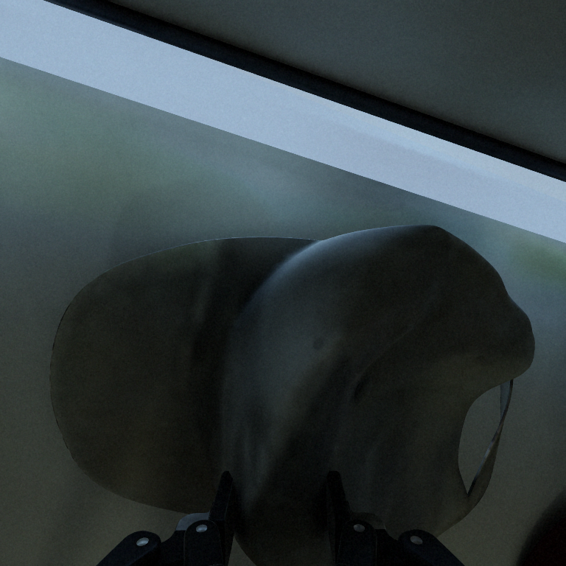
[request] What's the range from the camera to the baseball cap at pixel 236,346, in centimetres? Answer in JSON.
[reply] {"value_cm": 18.4}
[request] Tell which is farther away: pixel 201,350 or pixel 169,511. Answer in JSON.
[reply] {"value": "pixel 169,511"}
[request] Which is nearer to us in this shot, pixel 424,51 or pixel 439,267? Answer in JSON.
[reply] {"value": "pixel 439,267"}
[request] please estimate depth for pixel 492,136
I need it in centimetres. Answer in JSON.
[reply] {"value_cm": 23.8}
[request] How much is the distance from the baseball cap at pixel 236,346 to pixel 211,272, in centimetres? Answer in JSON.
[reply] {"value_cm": 4.5}
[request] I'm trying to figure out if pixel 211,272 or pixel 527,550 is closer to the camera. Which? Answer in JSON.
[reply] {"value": "pixel 211,272"}
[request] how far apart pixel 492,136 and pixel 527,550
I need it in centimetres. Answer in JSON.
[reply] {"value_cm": 33.7}
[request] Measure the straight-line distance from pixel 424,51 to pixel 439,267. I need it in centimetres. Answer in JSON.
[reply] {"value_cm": 11.3}
